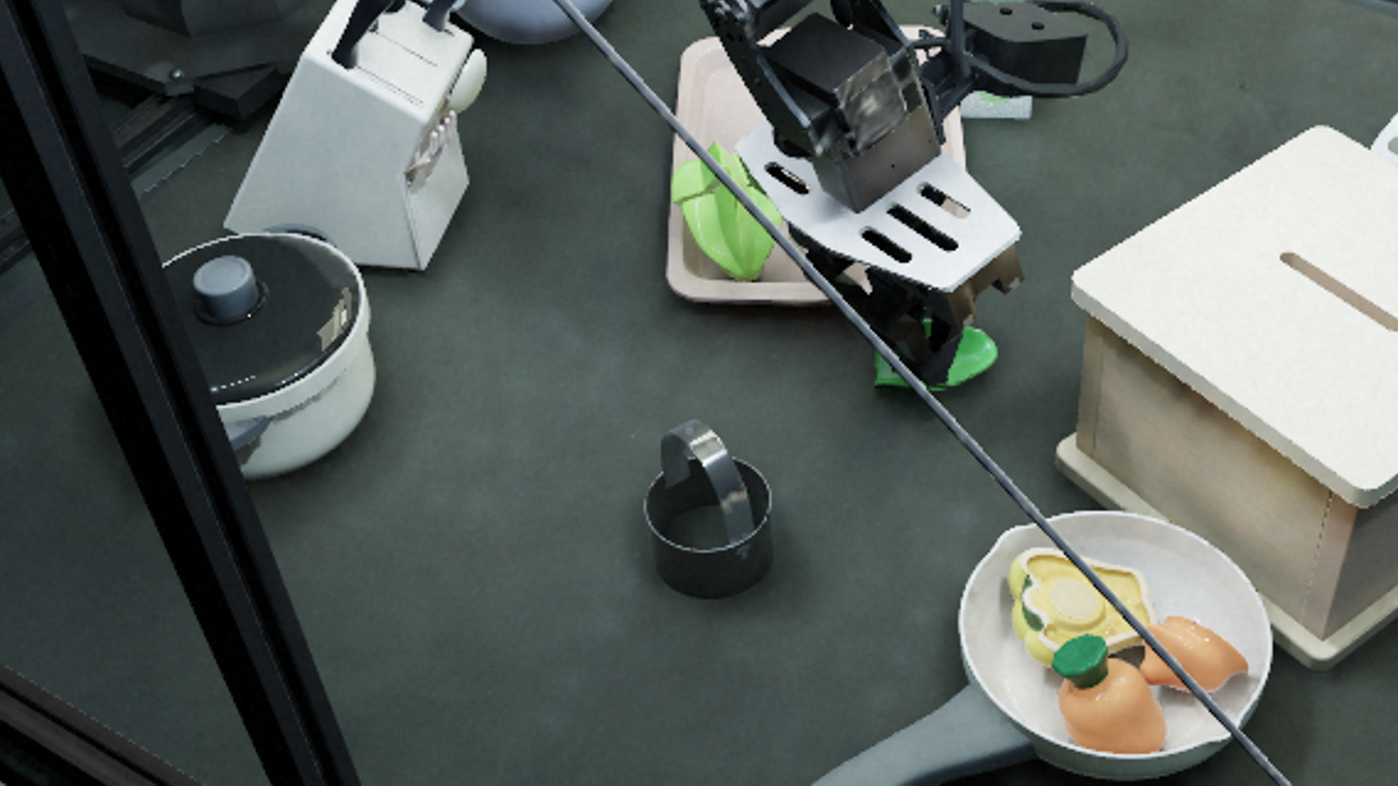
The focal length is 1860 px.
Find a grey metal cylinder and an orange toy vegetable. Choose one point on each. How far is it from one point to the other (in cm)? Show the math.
Grey metal cylinder: pixel (703, 477), depth ≈ 80.2 cm
Orange toy vegetable: pixel (1124, 701), depth ≈ 69.0 cm
Gap across the image ≈ 17.3 cm
Depth gap = 80.2 - 69.0 = 11.2 cm
Total distance = sqrt(gap across the image^2 + depth gap^2) = sqrt(17.3^2 + 11.2^2) = 20.6 cm
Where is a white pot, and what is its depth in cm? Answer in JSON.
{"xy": [276, 433], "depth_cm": 82.3}
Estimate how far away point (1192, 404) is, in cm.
72.0
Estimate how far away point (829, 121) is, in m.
0.708
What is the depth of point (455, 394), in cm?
87.9
